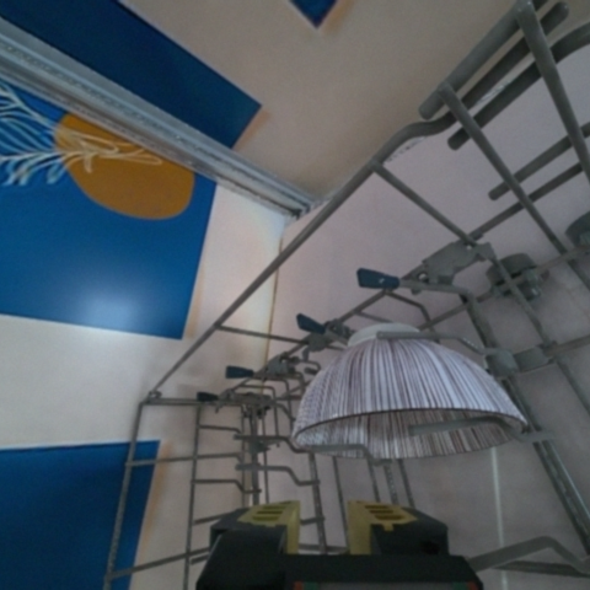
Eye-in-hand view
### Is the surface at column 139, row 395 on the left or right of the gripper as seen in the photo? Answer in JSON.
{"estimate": "left"}

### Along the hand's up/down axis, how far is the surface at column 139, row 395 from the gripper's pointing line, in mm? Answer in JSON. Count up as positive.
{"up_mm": 19}

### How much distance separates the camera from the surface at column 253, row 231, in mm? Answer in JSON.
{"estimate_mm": 487}

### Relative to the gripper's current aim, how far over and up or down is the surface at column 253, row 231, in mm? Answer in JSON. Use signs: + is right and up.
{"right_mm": -112, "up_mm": 269}

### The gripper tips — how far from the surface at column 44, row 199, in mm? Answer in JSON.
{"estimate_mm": 421}

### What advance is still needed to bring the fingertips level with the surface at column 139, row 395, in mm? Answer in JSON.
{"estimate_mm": 196}

